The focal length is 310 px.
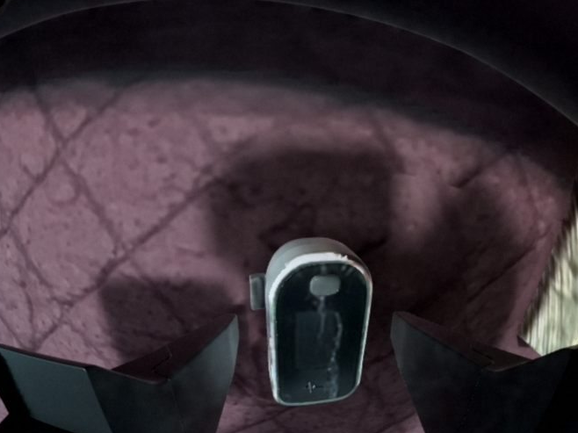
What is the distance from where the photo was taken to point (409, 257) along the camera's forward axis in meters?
0.12

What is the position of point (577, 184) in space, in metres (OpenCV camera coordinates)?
(0.140, -0.021, 0.106)

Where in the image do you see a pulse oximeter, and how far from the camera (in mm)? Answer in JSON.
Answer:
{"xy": [317, 342], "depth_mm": 90}

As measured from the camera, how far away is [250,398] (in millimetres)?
131

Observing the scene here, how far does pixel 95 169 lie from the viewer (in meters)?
0.10

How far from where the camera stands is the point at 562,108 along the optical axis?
0.07 meters

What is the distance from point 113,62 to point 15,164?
6.5 cm

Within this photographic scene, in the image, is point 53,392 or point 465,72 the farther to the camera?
point 465,72

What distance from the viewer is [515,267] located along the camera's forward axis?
119mm

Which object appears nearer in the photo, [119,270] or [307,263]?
[307,263]

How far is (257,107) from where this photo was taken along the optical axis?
0.332 feet

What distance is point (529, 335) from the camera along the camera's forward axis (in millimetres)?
118

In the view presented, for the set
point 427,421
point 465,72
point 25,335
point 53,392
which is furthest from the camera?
point 25,335

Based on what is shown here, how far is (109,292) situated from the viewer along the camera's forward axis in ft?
0.38

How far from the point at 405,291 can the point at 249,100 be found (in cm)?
9.4

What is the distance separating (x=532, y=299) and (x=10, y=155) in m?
0.26

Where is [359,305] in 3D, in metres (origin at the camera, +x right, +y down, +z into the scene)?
(0.021, 0.026, 0.089)

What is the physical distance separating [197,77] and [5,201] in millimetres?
107
